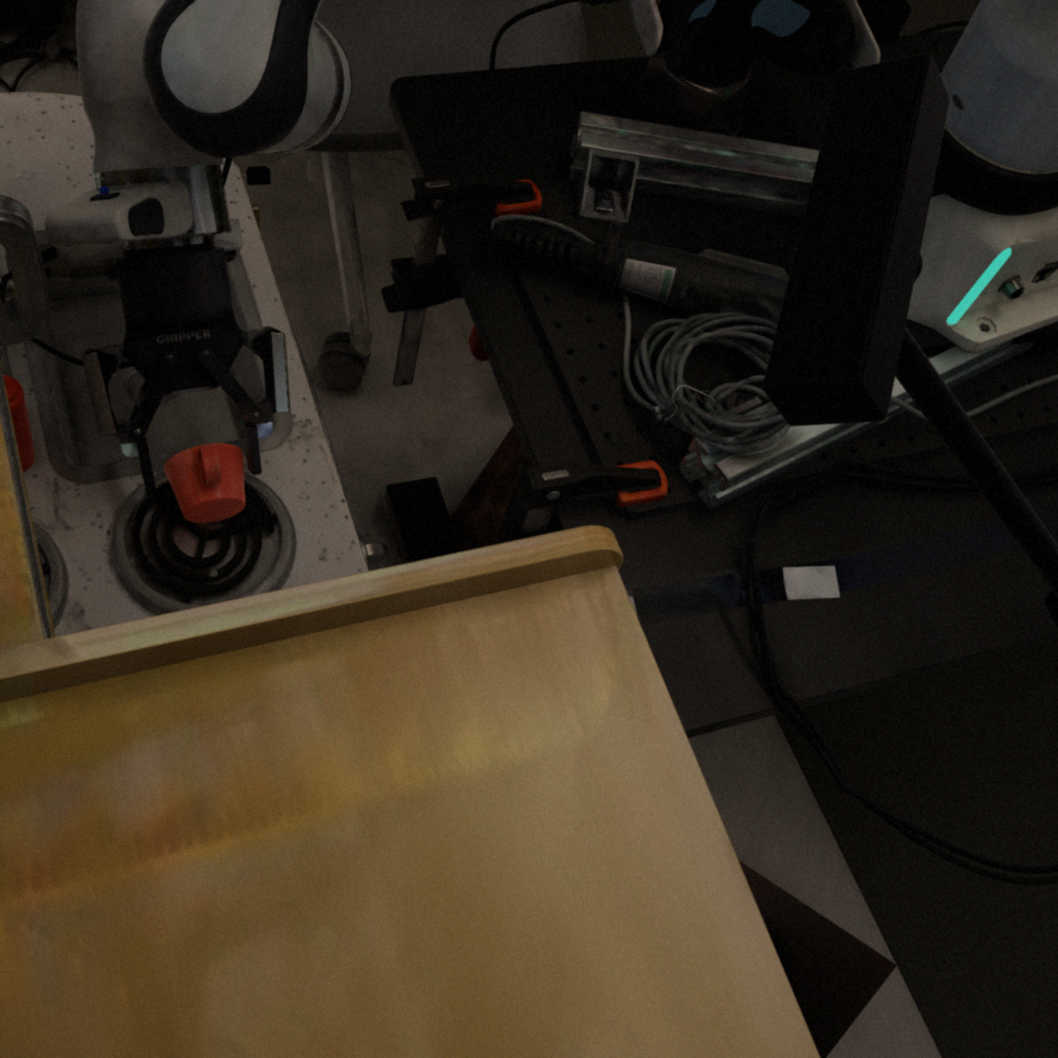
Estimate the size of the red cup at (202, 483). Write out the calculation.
True size ≈ 5.1 cm
Opposite edges: (173, 491), (243, 474)
Size in pixels = √((243 − 173)² + (491 − 474)²) = 72 px
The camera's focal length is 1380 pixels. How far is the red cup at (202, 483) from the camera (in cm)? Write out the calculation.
Distance = focal length × true size / size in pixels = 1380 × 5.1 / 72 = 97.7 cm
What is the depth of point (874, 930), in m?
1.566
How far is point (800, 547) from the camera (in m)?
0.958
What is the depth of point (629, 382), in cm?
97.6
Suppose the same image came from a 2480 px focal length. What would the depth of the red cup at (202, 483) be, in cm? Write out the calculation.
Distance = focal length × true size / size in pixels = 2480 × 5.1 / 72 = 175.7 cm
